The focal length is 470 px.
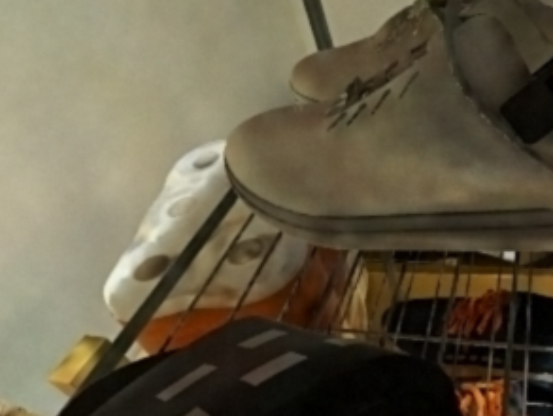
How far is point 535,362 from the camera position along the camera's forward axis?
0.49m

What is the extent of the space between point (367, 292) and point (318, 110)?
556 millimetres

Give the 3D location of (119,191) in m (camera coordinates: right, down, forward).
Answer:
(-0.238, -0.025, 0.890)

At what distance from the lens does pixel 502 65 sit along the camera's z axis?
195 mm

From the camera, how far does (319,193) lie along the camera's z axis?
10.93 inches

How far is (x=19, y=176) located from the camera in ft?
2.47

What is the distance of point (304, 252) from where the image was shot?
52.6 cm

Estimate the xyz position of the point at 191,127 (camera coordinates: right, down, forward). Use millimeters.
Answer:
(-144, -162, 1039)

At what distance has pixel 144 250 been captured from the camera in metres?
0.60

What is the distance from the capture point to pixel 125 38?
905 millimetres

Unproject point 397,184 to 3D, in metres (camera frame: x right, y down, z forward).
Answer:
(0.069, -0.013, 0.245)

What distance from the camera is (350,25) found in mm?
1352

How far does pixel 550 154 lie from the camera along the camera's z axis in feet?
0.64
